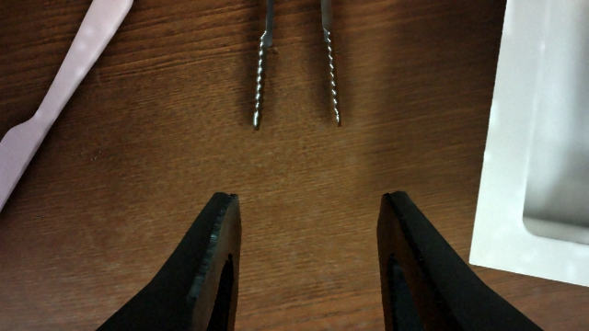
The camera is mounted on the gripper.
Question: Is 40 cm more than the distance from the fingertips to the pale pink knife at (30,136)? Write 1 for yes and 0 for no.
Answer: 1

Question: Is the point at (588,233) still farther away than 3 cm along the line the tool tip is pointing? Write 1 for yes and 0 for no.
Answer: 1

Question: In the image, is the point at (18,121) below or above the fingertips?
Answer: Above.

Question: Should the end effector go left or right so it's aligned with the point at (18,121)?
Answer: Left.

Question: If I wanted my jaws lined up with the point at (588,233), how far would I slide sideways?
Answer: Right by 12.8 cm.

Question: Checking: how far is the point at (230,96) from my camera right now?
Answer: 24.9 cm.

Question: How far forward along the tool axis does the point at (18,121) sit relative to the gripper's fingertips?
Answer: 14.1 cm.

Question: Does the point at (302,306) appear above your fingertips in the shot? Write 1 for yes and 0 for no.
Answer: 0.

